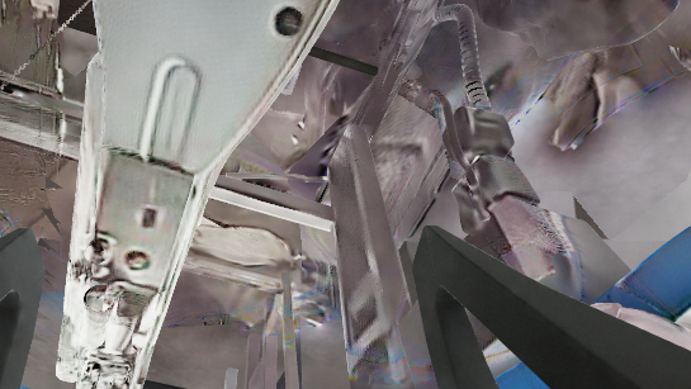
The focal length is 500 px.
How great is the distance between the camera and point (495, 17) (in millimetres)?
820

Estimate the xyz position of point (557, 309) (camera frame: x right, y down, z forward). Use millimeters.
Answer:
(30, 18, 82)

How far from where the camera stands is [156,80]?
14.9cm

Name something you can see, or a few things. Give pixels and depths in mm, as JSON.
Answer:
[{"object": "white sewing machine", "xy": [180, 91], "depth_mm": 152}]

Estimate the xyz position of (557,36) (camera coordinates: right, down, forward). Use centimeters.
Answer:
(25.6, -20.1, 72.8)

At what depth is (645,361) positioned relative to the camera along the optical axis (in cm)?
7.0

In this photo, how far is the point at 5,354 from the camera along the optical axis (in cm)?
8.8

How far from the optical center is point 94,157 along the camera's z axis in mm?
162

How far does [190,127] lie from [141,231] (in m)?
0.04

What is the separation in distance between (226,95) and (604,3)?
0.67m

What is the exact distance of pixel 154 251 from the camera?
17.9 cm

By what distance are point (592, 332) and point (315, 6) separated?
0.11 metres

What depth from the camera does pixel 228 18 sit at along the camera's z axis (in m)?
0.14

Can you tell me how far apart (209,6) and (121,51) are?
3.0 cm

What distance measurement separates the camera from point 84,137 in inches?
6.24
